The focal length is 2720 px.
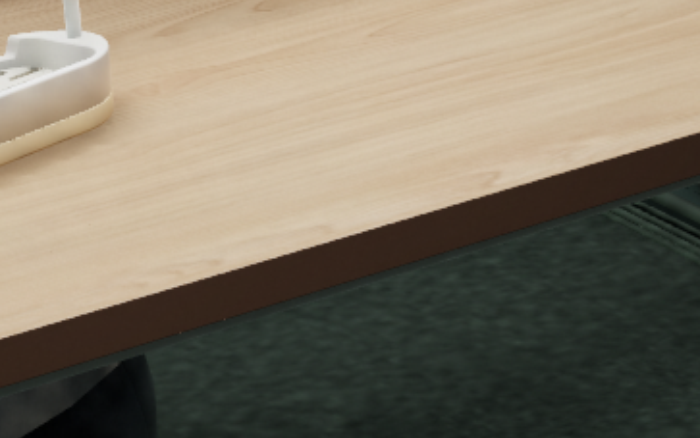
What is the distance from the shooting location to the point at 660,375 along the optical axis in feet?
7.446

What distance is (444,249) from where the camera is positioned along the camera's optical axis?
0.954m

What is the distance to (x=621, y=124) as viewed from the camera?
1016mm

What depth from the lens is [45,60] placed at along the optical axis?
1.070m

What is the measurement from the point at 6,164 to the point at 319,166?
11.8cm

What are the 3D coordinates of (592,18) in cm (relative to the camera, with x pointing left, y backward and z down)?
(-10.1, -113.5, -8.3)

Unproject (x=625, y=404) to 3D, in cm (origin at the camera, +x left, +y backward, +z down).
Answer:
(-22.4, -222.4, 15.1)

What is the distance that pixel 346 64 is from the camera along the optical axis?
43.16 inches

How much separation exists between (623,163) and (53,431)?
0.766 m

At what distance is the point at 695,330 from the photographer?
7.696ft

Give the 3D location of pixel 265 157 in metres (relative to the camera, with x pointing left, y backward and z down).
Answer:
(0.031, -1.003, -0.023)

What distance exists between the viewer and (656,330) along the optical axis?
235.0 cm

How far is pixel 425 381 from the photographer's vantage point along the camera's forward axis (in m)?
2.285

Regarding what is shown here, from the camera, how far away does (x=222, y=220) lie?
94.7 cm
